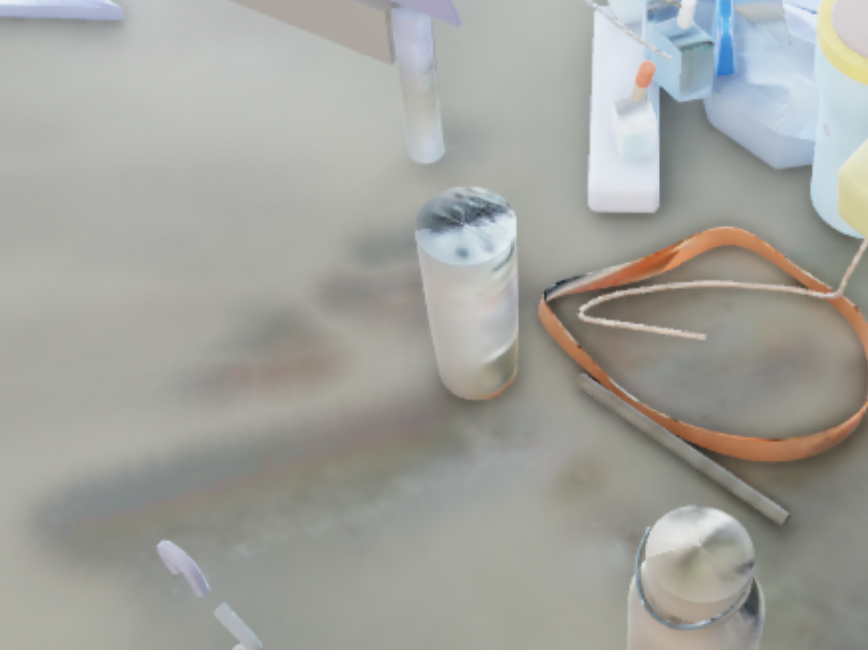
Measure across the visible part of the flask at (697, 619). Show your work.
Actual size ≈ 6.6 cm
Endpoints: (628, 618), (762, 621)
Apparent size = √((762 - 628)² + (621 - 618)²) = 134 px
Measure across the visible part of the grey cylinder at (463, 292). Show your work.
Actual size ≈ 5.8 cm
Endpoints: (425, 294), (518, 291)
Apparent size = √((518 - 425)² + (294 - 291)²) = 93 px
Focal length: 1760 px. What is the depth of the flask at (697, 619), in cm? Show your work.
Distance = focal length · actual size / apparent size = 1760 · 6.6 / 134 = 86.7 cm
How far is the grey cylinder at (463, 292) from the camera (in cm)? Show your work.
Distance = focal length · actual size / apparent size = 1760 · 5.8 / 93 = 109.8 cm
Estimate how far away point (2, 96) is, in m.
1.394
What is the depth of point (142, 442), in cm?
116.1
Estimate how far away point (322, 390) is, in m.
1.178
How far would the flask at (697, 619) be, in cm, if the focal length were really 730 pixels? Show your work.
Distance = focal length · actual size / apparent size = 730 · 6.6 / 134 = 36.0 cm
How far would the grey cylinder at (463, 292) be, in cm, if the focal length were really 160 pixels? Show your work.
Distance = focal length · actual size / apparent size = 160 · 5.8 / 93 = 10.0 cm
